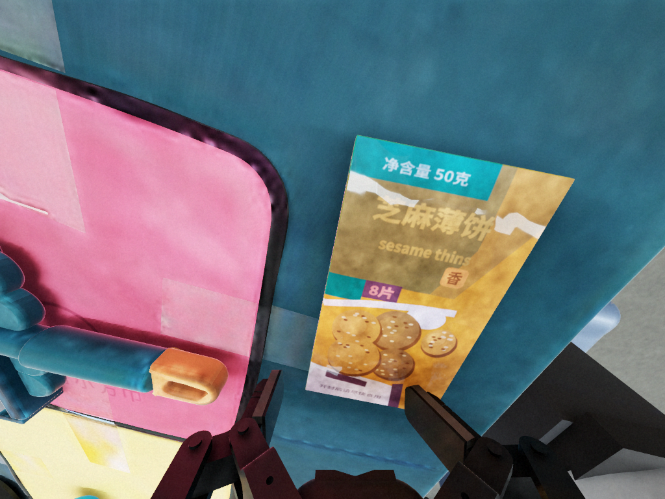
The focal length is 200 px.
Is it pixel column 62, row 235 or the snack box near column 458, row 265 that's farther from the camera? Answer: My answer is pixel column 62, row 235.
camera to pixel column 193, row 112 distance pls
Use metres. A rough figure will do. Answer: That's 0.10 m.
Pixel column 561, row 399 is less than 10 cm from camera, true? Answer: no
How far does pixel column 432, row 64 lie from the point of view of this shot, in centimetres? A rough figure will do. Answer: Depth: 9 cm.
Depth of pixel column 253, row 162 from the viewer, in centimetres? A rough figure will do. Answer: Roughly 10 cm.
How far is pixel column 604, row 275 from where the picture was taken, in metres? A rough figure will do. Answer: The depth is 0.12 m.
